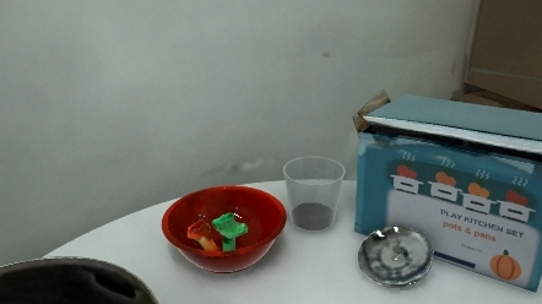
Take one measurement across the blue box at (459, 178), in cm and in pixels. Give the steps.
True size ≈ 22.1 cm
Opposite edges: (447, 263), (470, 104)
Apparent size = √((470 − 447)² + (263 − 104)²) = 161 px
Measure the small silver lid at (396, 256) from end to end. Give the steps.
True size ≈ 9.2 cm
Opposite edges: (358, 256), (433, 256)
Apparent size = 433 − 358 = 75 px
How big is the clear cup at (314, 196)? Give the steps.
True size ≈ 11.5 cm
Opposite edges: (314, 156), (314, 231)
Apparent size = 231 − 156 = 75 px
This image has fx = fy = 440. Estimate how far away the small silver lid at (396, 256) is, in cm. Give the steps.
Distance from the camera = focal length × true size ÷ apparent size = 440 × 9.2 ÷ 75 = 54.0 cm
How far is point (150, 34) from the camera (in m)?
0.79
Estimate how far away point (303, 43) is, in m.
0.92
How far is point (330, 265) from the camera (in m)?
0.57
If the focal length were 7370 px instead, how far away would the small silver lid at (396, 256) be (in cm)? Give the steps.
Distance from the camera = focal length × true size ÷ apparent size = 7370 × 9.2 ÷ 75 = 904.1 cm
